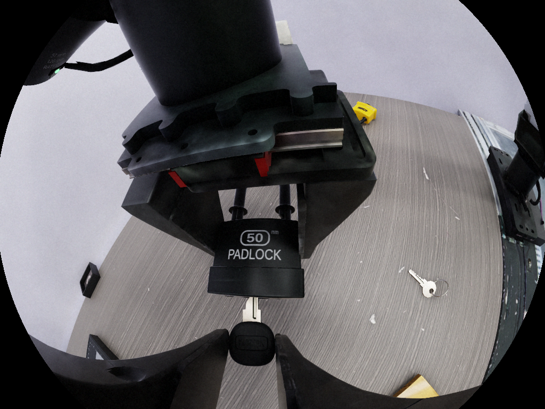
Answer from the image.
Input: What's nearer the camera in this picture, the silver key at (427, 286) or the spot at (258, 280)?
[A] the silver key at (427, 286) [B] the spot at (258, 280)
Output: [B] the spot at (258, 280)
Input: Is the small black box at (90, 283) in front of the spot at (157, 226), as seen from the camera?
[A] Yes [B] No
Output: [B] No
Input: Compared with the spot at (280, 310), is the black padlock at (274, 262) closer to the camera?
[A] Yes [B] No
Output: [A] Yes
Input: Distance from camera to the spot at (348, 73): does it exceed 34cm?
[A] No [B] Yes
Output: [B] Yes
